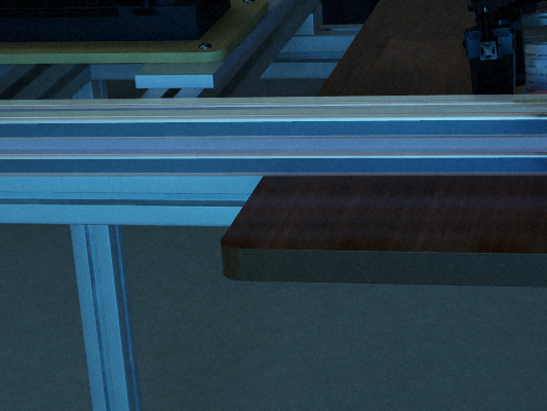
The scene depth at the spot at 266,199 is 957 mm.
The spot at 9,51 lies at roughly 1102 mm from the camera.
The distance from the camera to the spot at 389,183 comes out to 968 mm.
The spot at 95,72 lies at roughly 1431 mm from the camera.
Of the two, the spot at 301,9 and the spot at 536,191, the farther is the spot at 301,9.
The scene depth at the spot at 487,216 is 907 mm.
